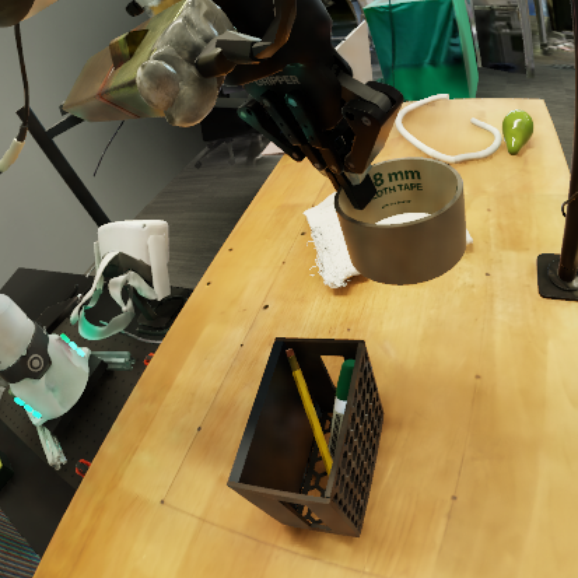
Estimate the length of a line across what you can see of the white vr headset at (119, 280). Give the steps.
Actual span ≈ 20.1 cm
Endpoints: (117, 222), (121, 331)
Apparent span = √((121 − 117)² + (331 − 222)²) = 109 px
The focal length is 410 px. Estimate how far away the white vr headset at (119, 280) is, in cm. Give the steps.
Distance = focal length × actual span ÷ apparent span = 410 × 20.1 ÷ 109 = 75.6 cm
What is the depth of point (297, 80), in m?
0.192
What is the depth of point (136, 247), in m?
0.699
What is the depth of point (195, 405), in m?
0.516
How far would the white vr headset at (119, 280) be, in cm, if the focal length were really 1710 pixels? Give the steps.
Distance = focal length × actual span ÷ apparent span = 1710 × 20.1 ÷ 109 = 315.3 cm
